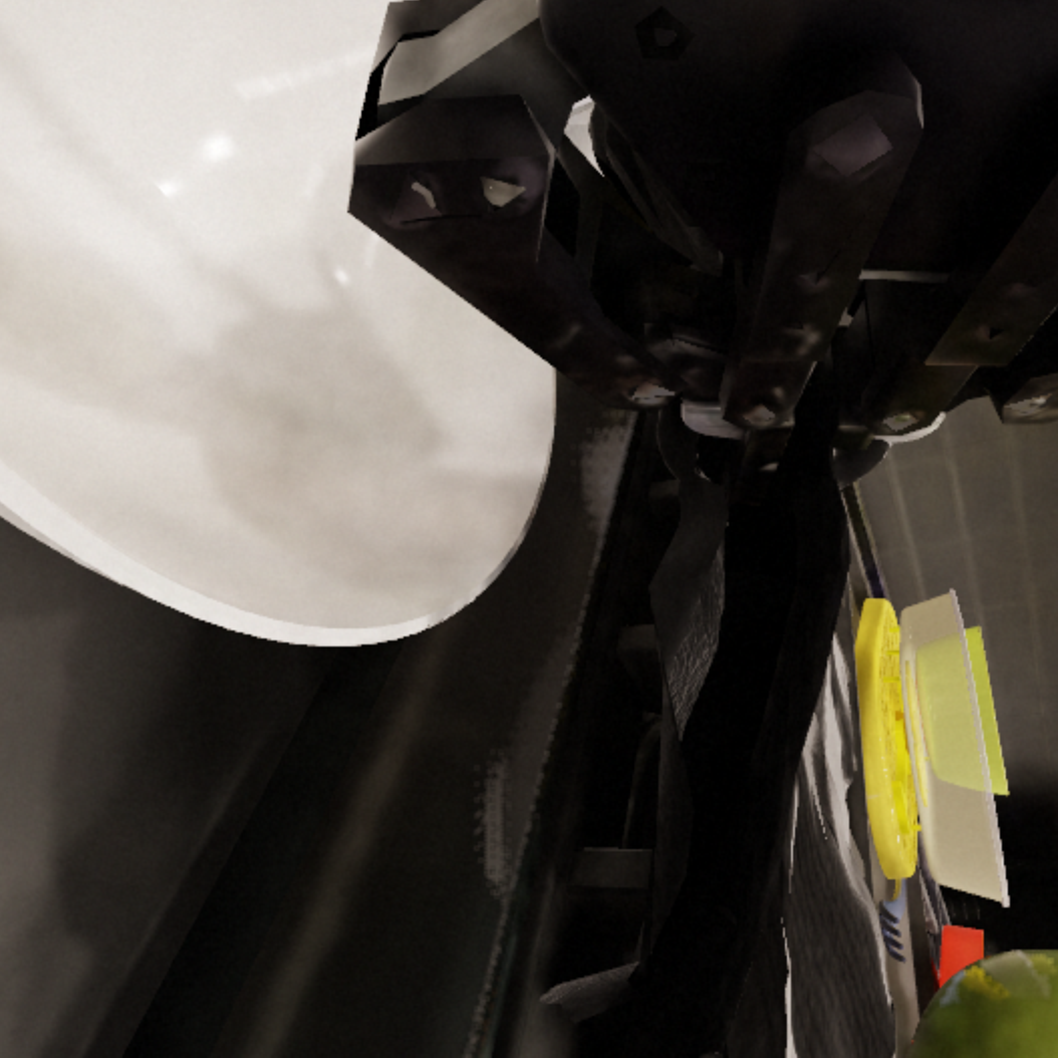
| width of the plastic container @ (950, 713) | 0.04 metres. |
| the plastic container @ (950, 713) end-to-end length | 0.18 metres. |
